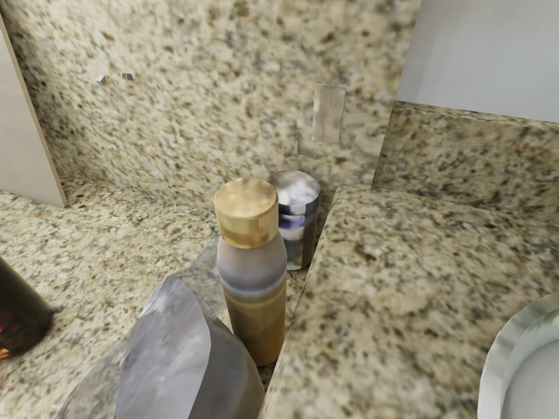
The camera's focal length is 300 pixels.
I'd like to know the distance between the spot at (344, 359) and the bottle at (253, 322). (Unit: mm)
79 mm

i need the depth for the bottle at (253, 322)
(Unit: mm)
253 mm

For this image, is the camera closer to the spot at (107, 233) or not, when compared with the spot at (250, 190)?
no

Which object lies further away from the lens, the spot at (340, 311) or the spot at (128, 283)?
the spot at (128, 283)

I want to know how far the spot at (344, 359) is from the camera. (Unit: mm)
222 mm

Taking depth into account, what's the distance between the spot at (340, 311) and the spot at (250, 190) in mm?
133 mm

